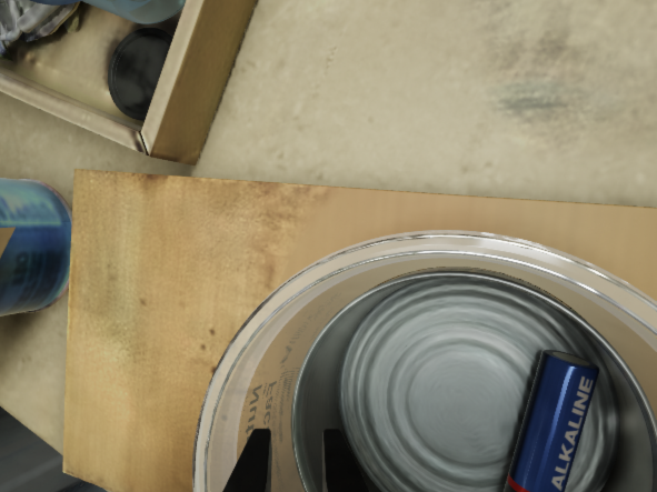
Q1. Tell me the sideways distance I'd have to cover to line up with the spot at x=188, y=14. Measure in centimetres.
A1. Left by 4.0 cm.

Q2. What lateral correction lines the TCP up with the spot at x=635, y=87 (centimetres)?
A2. Right by 11.0 cm.

Q3. How much approach distance remains between the fingertips and the spot at x=635, y=87 (centimetres)?
A3. Approximately 9.1 cm.

